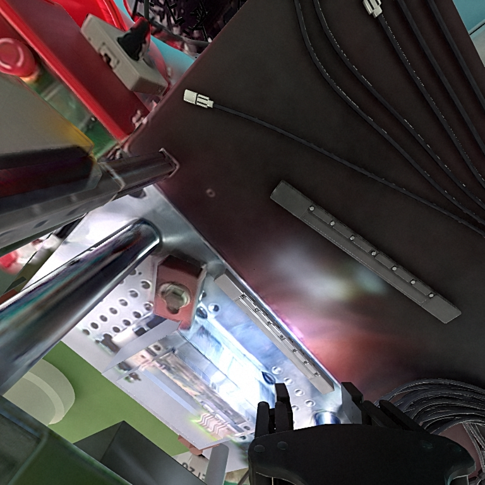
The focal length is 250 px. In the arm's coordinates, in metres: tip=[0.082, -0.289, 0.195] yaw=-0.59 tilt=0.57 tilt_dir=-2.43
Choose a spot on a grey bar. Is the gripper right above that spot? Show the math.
Grey bar: pixel (256, 316)
Where the gripper would land: (305, 295)
Gap right in the picture ≈ -0.053 m
Gap up in the picture ≈ -0.031 m
Picture right, in the arm's axes = (cos(yaw), sin(yaw)) = (cos(-0.59), sin(-0.59)) = (0.831, -0.556)
Picture up, in the arm's axes = (-sin(yaw), cos(yaw)) = (0.556, 0.831)
Move = gap right * picture right + gap up * picture up = -0.053 * (0.831, -0.556) + (-0.031) * (0.556, 0.831) = (-0.061, 0.004) m
Goal = tip + move = (0.082, -0.289) + (-0.061, 0.004) = (0.021, -0.285) m
Distance to move = sqrt((-0.061)^2 + 0.004^2) = 0.061 m
Lined up (within 0.02 m)? 0.061 >= 0.02, so no
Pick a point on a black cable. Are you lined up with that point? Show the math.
Black cable: pixel (202, 101)
Where the gripper would land: (305, 295)
Gap right in the picture ≈ -0.095 m
Gap up in the picture ≈ 0.189 m
Picture right, in the arm's axes = (cos(yaw), sin(yaw)) = (cos(-0.59), sin(-0.59)) = (0.831, -0.556)
Picture up, in the arm's axes = (-sin(yaw), cos(yaw)) = (0.556, 0.831)
Move = gap right * picture right + gap up * picture up = -0.095 * (0.831, -0.556) + 0.189 * (0.556, 0.831) = (0.026, 0.210) m
Goal = tip + move = (0.082, -0.289) + (0.026, 0.210) = (0.108, -0.079) m
Distance to move = sqrt(0.026^2 + 0.210^2) = 0.212 m
Lined up (within 0.02 m)? 0.212 >= 0.02, so no
